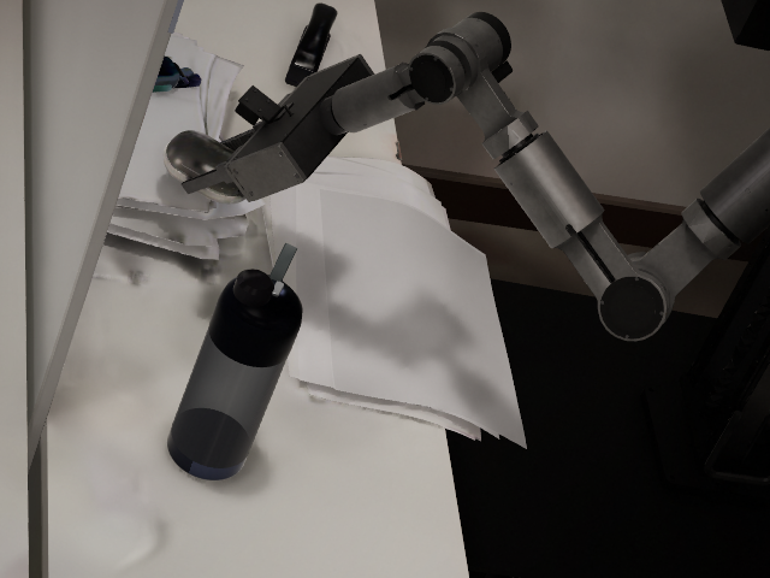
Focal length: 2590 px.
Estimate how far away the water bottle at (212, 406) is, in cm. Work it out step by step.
Physical size ≈ 7.5 cm
Edges: (182, 395), (259, 424)
Size in pixels = √((259 - 182)² + (424 - 395)²) = 82 px
Distance from the camera = focal length × physical size / size in pixels = 2590 × 7.5 / 82 = 236.9 cm
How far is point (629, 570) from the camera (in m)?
2.999
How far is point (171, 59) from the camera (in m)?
2.741
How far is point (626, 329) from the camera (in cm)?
235.6
